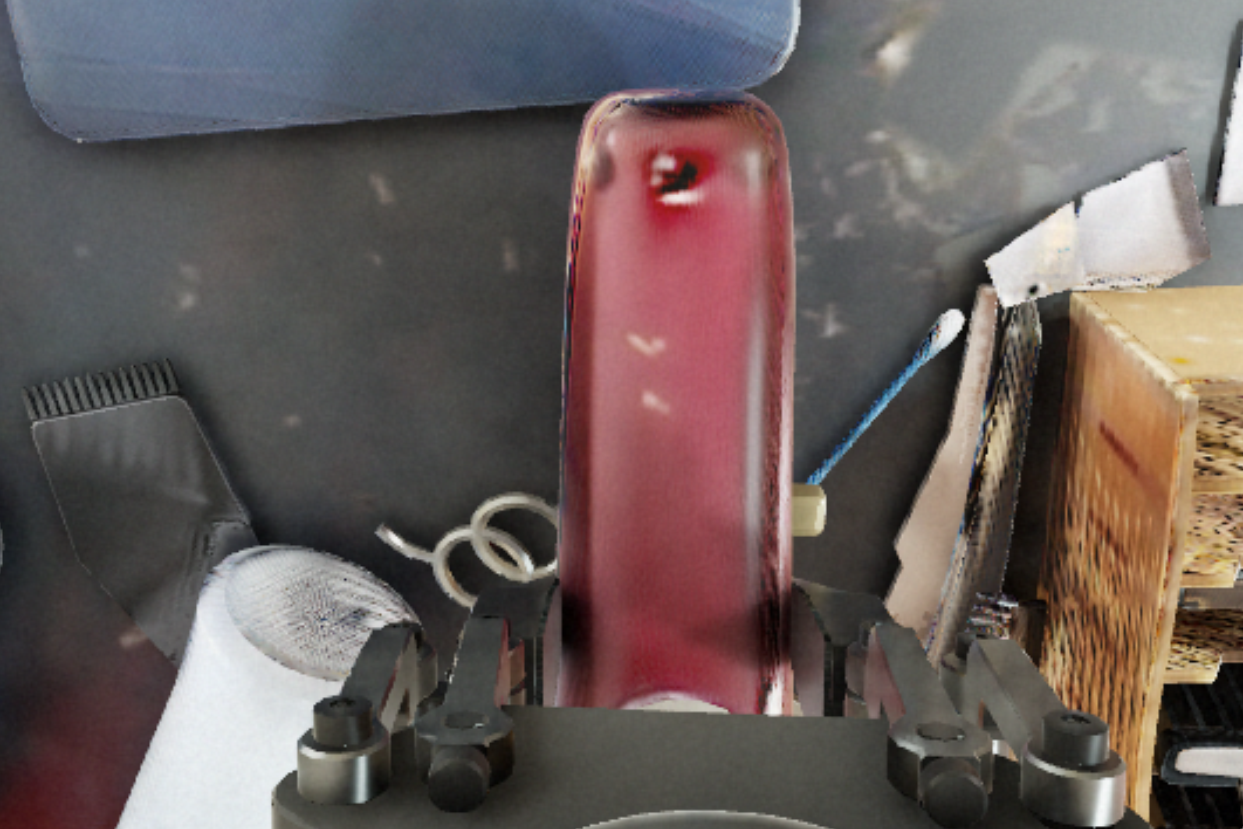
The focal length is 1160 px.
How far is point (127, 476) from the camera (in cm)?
28.8
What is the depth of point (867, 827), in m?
0.119
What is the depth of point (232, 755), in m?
0.258
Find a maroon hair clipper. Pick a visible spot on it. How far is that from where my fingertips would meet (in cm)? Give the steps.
Where the fingertips would meet: at (672, 589), depth ≈ 23.9 cm
Maroon hair clipper: at (635, 603), depth ≈ 20.9 cm
Ahead = object depth - fingertip depth = 20.9 - 23.9 = -3.0 cm
Right of the fingertips ≈ -0.9 cm
Down from the fingertips ≈ -0.2 cm
Straight-line distance = √(ahead² + right² + down²) = √((-3.0)² + (-0.9)² + (-0.2)²) = 3.1 cm
